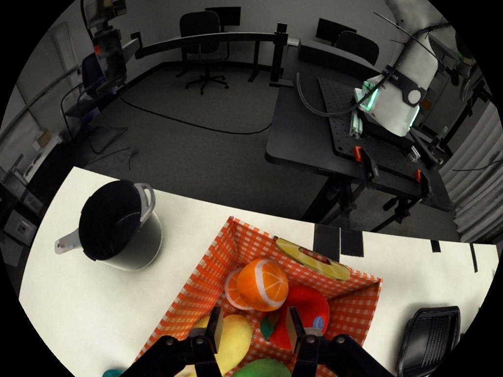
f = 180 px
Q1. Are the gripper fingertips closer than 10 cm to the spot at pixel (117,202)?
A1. nope

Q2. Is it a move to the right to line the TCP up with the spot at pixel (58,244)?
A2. nope

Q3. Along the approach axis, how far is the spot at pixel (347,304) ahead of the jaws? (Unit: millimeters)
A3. ~32 mm

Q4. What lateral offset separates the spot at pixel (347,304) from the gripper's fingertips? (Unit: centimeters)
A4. right: 10.9 cm

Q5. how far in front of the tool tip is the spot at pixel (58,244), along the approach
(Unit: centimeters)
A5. ~1.8 cm

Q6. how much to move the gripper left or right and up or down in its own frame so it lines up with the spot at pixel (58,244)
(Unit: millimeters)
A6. left: 293 mm, up: 21 mm

